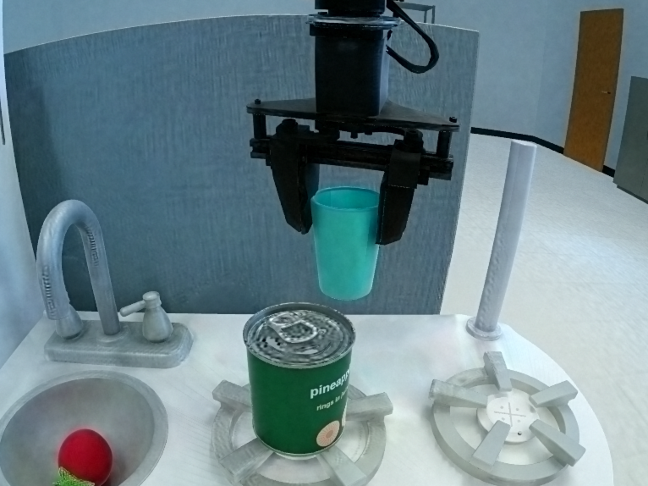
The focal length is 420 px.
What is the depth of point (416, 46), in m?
0.361
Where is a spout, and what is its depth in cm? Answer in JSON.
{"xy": [59, 225], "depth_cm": 26.1}
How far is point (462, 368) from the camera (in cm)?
38.2
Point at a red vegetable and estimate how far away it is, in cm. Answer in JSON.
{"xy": [75, 453], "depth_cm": 28.1}
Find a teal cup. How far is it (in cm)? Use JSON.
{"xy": [350, 233], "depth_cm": 20.7}
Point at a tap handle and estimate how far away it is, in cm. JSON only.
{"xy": [162, 324], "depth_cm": 37.1}
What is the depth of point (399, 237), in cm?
20.5
